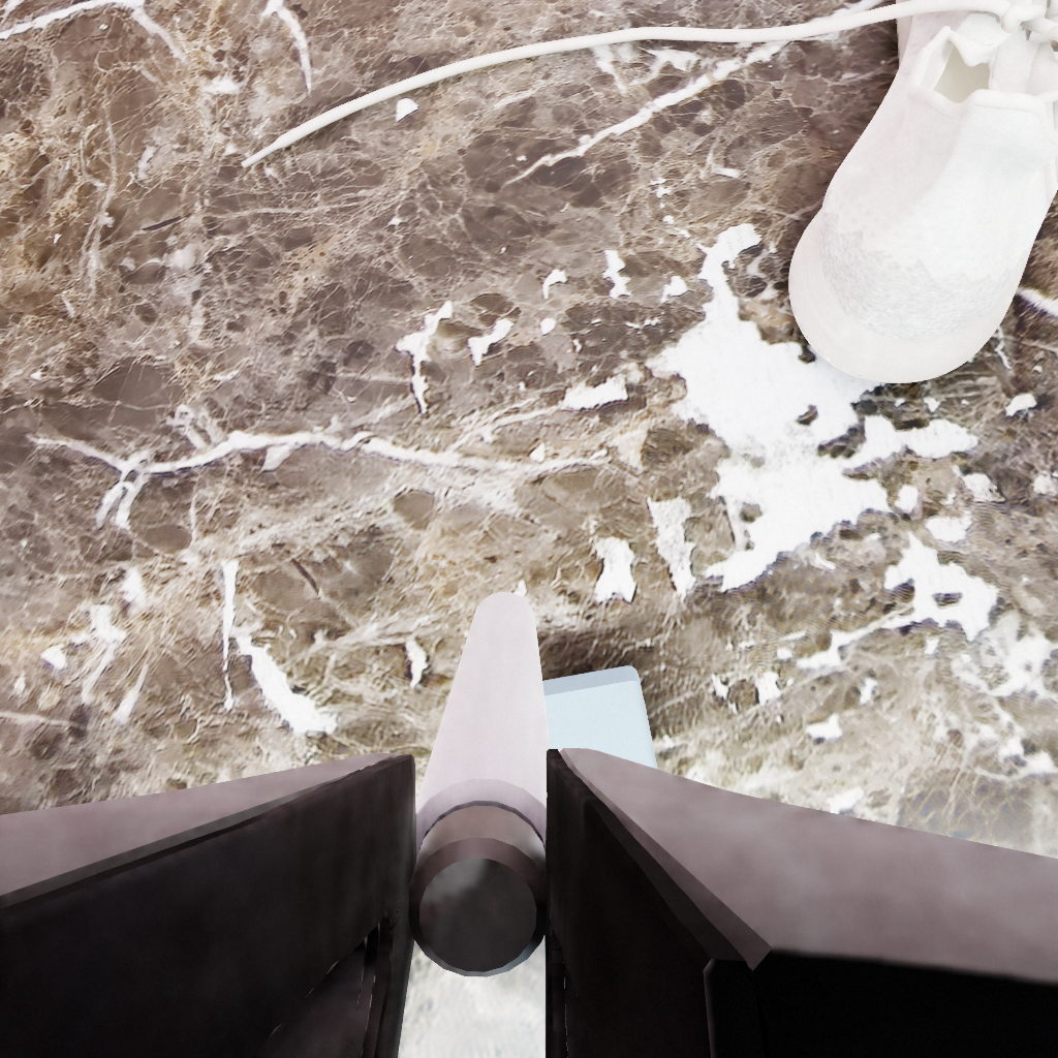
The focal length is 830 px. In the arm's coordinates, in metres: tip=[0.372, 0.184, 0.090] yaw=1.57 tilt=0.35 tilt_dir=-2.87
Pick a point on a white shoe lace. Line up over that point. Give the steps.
White shoe lace: at (937, 5)
Where the gripper would land: (489, 834)
Error right in the picture ≈ 0.121 m
Error up in the picture ≈ 0.231 m
Picture right, in the arm's axes = (cos(yaw), sin(yaw)) = (cos(1.57), sin(1.57)) = (0.001, 1.000)
Picture up, in the arm's axes = (-sin(yaw), cos(yaw)) = (-1.000, 0.001)
Move = error right × picture right + error up × picture up = 0.121 × (0.001, 1.000) + 0.231 × (-1.000, 0.001) = (-0.231, 0.121) m
Goal = tip + move = (0.372, 0.184) + (-0.231, 0.121) = (0.141, 0.305) m
Distance to move = √((-0.231)² + 0.121²) = 0.261 m
Lined up to begin with (within 0.02 m)? 0.261 ≥ 0.02, so no
